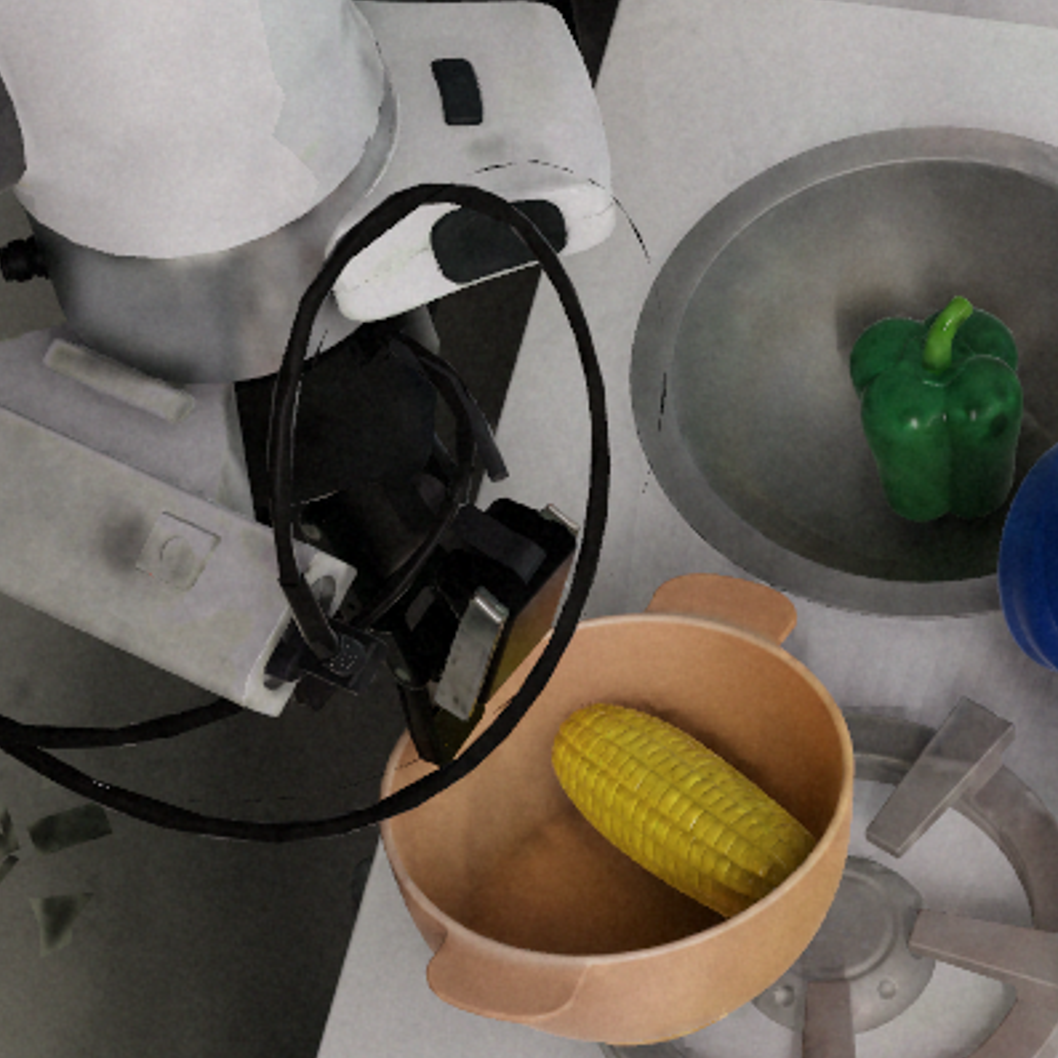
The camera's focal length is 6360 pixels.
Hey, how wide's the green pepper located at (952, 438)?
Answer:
0.04 metres
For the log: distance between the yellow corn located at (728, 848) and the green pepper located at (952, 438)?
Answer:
0.20 metres
